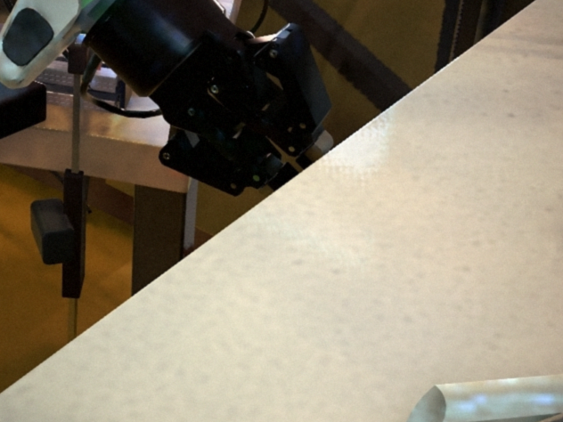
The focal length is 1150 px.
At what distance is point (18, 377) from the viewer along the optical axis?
5.812 feet

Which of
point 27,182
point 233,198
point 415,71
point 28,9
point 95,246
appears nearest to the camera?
point 28,9

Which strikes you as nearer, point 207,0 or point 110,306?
point 207,0

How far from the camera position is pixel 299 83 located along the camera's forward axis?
65.1 centimetres

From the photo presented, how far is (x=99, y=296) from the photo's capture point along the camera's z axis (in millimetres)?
1956

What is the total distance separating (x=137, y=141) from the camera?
939 mm

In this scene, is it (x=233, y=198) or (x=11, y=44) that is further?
(x=233, y=198)

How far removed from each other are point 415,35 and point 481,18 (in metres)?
0.122

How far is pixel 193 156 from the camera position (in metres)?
0.722

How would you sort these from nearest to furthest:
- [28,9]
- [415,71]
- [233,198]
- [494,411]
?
[494,411] < [28,9] < [415,71] < [233,198]

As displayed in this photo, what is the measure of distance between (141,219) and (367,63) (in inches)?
18.98

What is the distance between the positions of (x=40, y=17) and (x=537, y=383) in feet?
1.216

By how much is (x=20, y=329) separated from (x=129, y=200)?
361 mm

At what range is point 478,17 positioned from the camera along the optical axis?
1.481 meters

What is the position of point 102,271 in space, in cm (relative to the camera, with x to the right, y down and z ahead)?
(-31.5, 10.6, 201.8)

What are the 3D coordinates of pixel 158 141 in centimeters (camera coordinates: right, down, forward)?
(-10.1, -5.8, 94.2)

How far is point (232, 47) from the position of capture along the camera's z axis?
65.9 cm

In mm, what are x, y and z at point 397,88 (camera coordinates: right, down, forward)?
(162, -171, 1599)

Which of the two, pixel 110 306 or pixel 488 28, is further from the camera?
pixel 110 306

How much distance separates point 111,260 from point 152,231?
30.65 inches

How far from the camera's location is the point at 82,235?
99.7 centimetres

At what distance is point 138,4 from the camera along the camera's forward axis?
0.648 meters

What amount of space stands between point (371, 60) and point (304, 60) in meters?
0.960
